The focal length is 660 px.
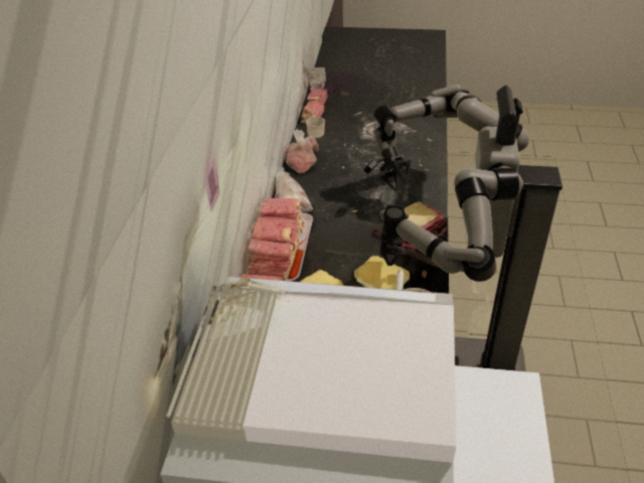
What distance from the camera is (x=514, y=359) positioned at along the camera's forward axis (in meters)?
2.58

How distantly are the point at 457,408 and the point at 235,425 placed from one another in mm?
601

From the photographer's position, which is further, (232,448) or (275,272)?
(275,272)

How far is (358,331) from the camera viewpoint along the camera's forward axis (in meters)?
1.44

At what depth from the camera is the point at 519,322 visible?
2.44m

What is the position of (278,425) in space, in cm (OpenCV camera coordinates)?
(-8.4, 35.3, 127.0)

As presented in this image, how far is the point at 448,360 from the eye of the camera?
1370mm

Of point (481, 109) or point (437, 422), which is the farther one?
point (481, 109)

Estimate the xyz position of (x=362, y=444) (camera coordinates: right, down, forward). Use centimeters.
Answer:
(7.8, 38.6, 125.7)

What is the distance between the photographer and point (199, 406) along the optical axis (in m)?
1.30

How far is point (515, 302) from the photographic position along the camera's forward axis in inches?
93.68

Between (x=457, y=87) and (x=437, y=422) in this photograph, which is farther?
(x=457, y=87)

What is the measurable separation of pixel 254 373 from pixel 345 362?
193 millimetres

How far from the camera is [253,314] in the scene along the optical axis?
148.4 cm

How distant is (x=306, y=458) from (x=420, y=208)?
125.3cm

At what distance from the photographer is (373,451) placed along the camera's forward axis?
1267 mm

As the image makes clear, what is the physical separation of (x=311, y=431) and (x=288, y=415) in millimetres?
59
